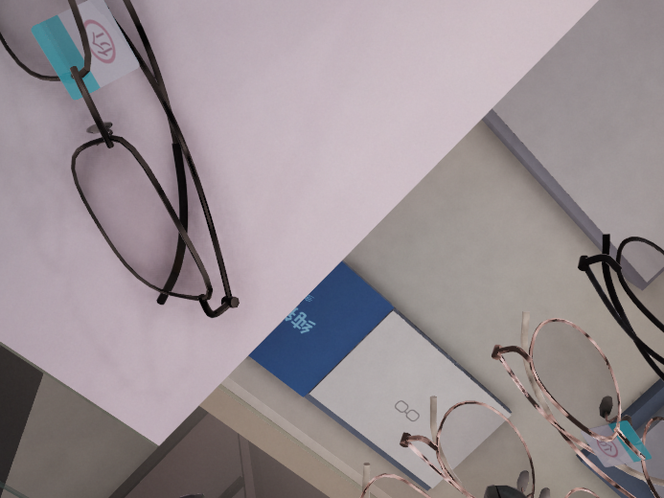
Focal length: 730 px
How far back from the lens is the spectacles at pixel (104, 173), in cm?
19.2 cm
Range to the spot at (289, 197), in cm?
22.0 cm
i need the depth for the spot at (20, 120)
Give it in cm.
19.9 cm
